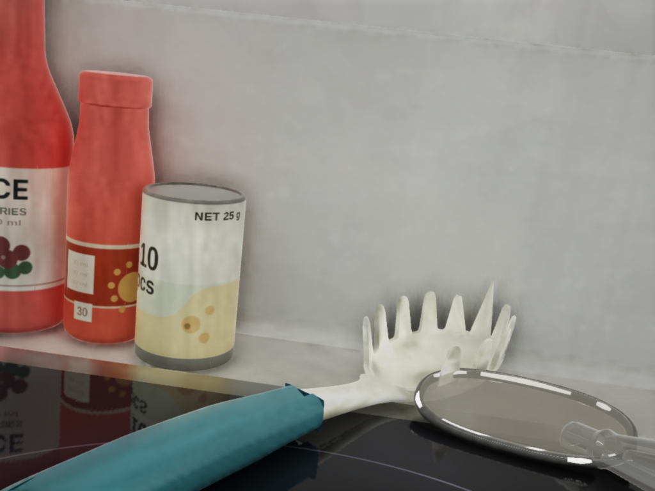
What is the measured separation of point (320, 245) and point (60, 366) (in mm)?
88

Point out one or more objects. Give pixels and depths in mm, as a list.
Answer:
- food container [173, 268]: 213 mm
- teal handled utensil [393, 375]: 224 mm

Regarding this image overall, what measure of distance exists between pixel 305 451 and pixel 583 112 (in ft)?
0.435

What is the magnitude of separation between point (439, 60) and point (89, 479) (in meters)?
0.158

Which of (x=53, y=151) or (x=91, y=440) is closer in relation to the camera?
(x=91, y=440)

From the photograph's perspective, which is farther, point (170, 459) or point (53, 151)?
point (53, 151)

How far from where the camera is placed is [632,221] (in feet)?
0.788

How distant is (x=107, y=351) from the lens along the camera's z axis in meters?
0.229

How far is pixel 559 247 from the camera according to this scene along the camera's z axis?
0.244m

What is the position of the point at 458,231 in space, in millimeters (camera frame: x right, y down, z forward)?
(41, -4, 246)

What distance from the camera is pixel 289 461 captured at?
168 millimetres

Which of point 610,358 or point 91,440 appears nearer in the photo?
point 91,440

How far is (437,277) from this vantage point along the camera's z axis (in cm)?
25.0

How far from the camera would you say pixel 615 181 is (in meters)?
0.238

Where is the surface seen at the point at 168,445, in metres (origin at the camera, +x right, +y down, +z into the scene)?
(-0.029, 0.037, 0.145)

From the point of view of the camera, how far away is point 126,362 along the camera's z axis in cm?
22.2

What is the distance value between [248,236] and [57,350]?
68 mm

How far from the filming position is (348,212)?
0.249 m
